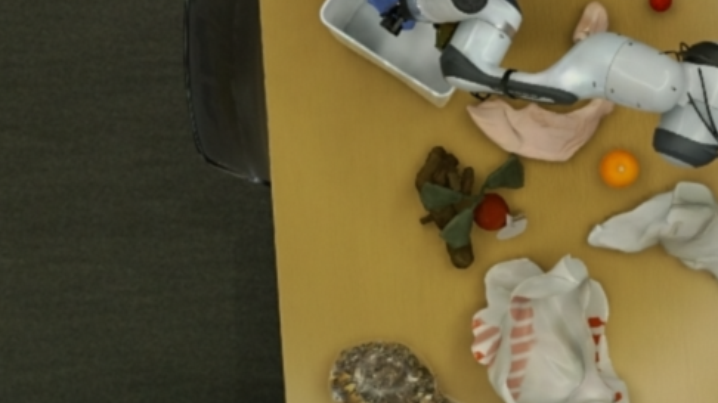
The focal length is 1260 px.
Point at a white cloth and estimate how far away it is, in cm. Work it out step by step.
Location: (693, 228)
Edge pixels: (668, 253), (690, 183)
Apparent size = √((690 - 668)² + (253 - 183)²) = 73 px
Actual size ≈ 14.2 cm
Depth = focal length · actual size / apparent size = 1260 · 14.2 / 73 = 245.1 cm
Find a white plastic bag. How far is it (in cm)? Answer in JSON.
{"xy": [538, 310], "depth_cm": 242.4}
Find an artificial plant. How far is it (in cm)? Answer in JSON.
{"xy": [485, 216], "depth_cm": 238.1}
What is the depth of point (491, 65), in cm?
217.0
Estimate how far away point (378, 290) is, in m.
2.43
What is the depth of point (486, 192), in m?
2.45
